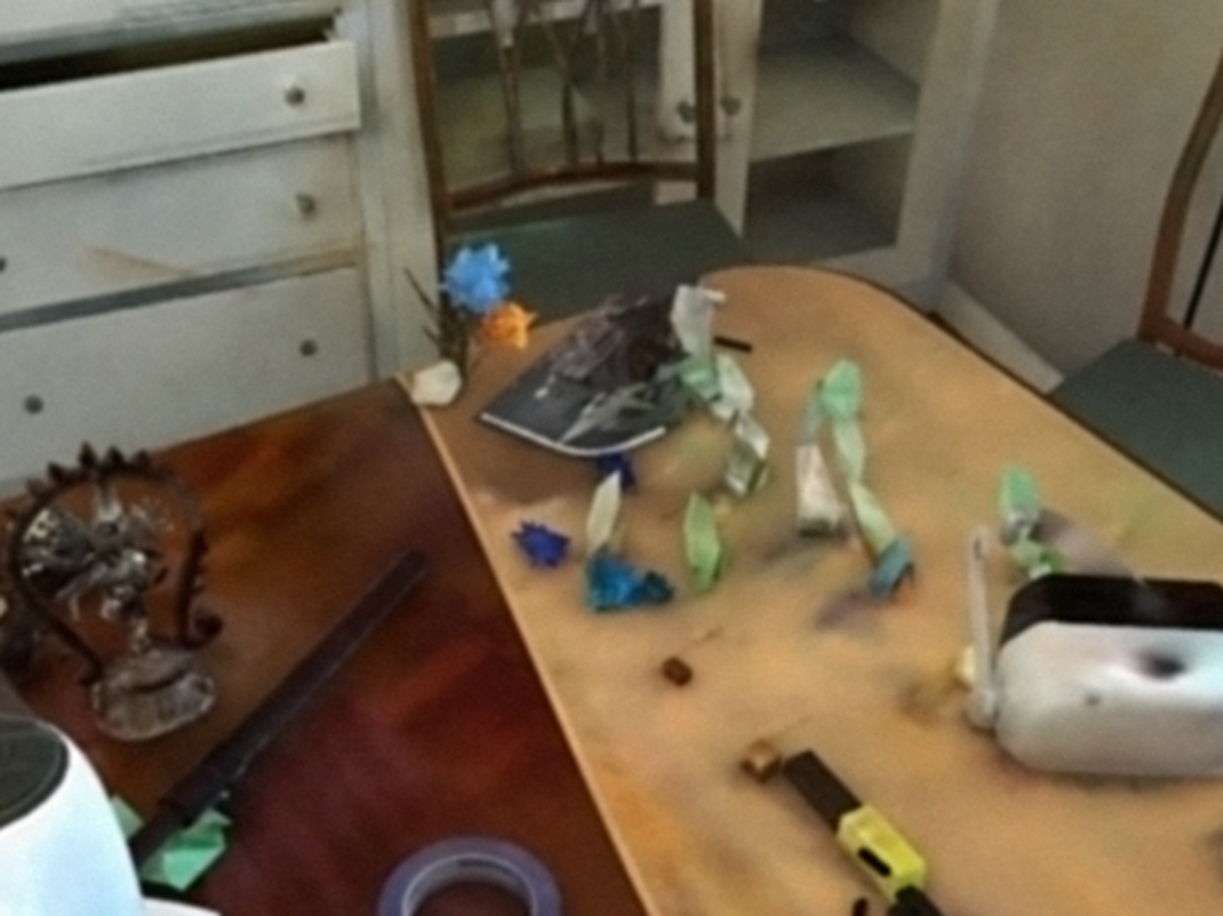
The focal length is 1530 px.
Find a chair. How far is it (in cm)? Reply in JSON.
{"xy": [559, 273], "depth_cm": 215.2}
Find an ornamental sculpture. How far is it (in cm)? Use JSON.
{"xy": [160, 672], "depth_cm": 104.9}
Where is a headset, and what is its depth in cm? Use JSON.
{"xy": [1126, 693], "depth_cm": 98.7}
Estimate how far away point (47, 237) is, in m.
2.153
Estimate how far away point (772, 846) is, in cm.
99.1
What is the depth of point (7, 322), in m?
2.217
